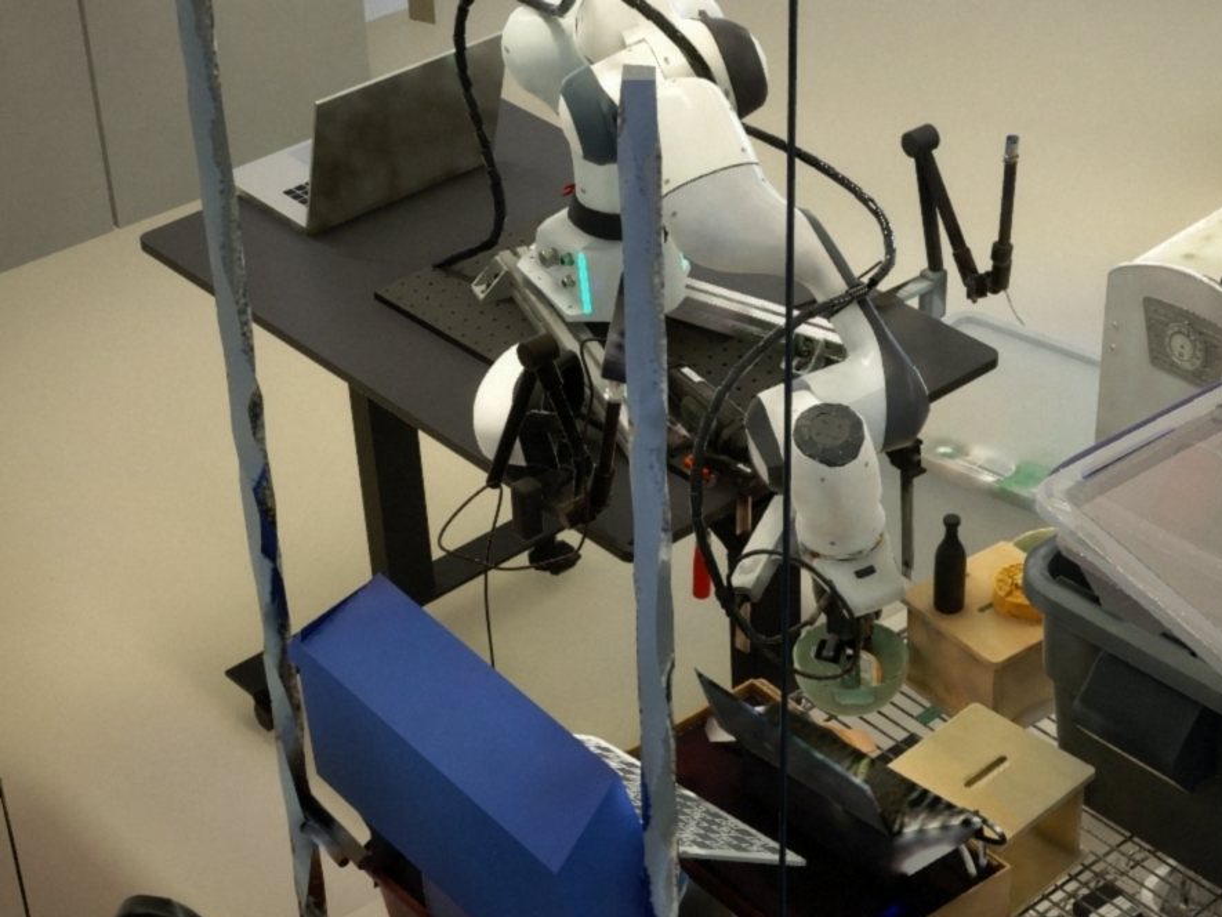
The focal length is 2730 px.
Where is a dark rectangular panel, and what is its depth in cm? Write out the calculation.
Location: (889, 812)
Edges: (836, 853), (886, 766)
Apparent span = √((886 - 836)² + (853 - 766)²) = 100 px
True span ≈ 8.6 cm
Distance = focal length × true span / apparent span = 2730 × 8.6 / 100 = 234.8 cm
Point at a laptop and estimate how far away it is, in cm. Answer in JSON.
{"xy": [354, 131], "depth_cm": 350.6}
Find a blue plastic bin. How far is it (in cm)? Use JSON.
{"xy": [449, 747], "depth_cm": 202.5}
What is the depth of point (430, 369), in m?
3.306
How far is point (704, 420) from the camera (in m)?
2.638
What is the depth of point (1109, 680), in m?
2.480
